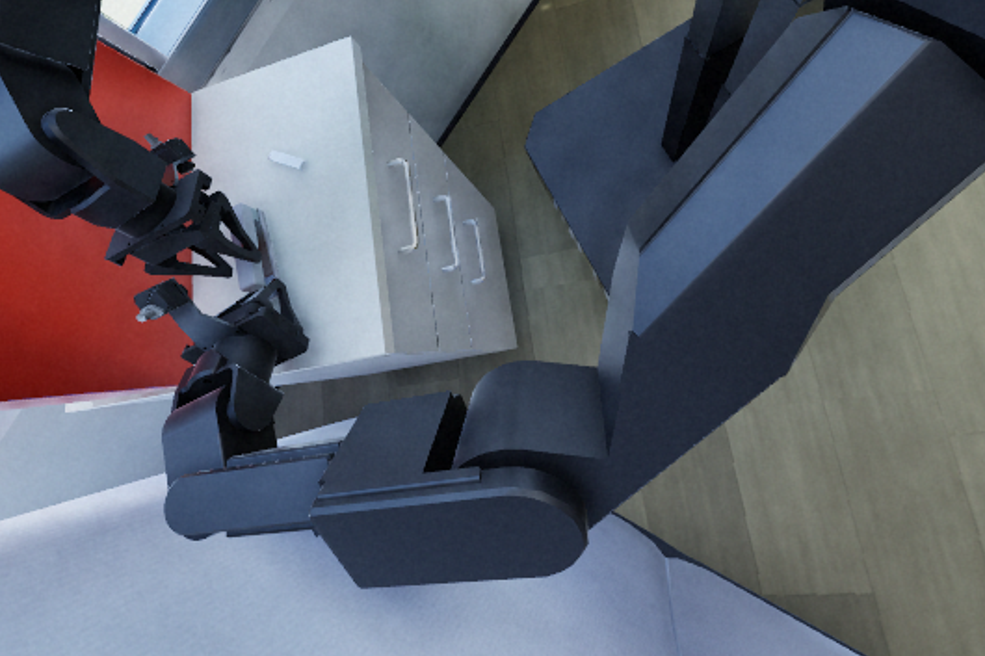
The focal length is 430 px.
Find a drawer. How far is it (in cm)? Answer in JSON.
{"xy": [485, 324], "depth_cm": 90.9}
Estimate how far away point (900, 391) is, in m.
0.994
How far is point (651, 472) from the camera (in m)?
0.242
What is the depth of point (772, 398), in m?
1.053
